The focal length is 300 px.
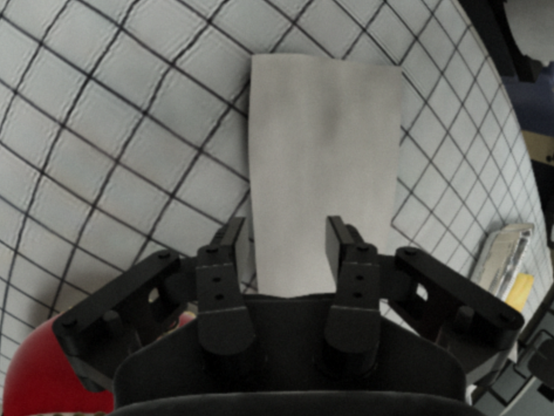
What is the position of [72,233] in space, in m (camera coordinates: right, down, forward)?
(-0.154, 0.022, 0.185)

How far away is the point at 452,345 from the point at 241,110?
0.182 metres

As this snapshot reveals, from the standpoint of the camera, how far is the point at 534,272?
1.762ft

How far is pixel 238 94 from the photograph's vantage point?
0.190 m

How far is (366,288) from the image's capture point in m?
0.077

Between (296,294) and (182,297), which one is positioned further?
(296,294)

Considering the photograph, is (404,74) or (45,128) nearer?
(45,128)

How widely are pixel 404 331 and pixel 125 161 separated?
0.189m

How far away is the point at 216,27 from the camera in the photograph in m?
0.168

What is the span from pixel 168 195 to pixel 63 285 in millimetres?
124

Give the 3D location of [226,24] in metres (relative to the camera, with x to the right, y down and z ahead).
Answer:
(-0.035, -0.122, 0.169)

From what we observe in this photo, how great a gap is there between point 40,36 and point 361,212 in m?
0.294

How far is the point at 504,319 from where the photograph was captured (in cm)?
6.0

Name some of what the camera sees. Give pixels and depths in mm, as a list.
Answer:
- metal tray (497,265): 409 mm

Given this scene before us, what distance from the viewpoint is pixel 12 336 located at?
0.630 feet

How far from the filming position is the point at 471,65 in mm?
245

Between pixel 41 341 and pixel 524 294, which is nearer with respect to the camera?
pixel 41 341

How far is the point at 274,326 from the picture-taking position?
73mm
